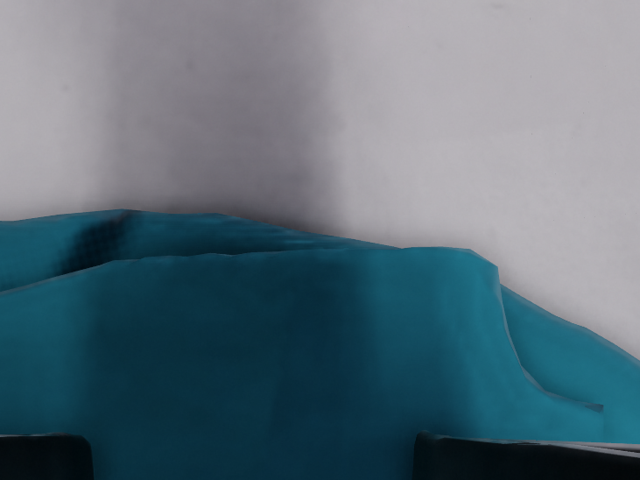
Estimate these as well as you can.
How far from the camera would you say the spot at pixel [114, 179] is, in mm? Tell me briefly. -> Around 132 millimetres.
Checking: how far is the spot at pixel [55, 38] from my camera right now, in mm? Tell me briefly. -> 142 millimetres.
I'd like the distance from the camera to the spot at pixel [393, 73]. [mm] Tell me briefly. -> 141 millimetres or so.
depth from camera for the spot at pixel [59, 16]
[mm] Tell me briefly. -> The camera is 144 millimetres from the spot at pixel [59, 16].
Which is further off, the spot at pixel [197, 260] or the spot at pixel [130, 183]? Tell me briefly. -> The spot at pixel [130, 183], by depth.
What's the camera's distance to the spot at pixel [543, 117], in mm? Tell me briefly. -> About 139 millimetres.
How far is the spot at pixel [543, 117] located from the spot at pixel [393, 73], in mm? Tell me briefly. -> Somewhere around 41 millimetres.
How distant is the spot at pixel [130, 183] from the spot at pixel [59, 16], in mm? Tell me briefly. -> My estimate is 57 millimetres.
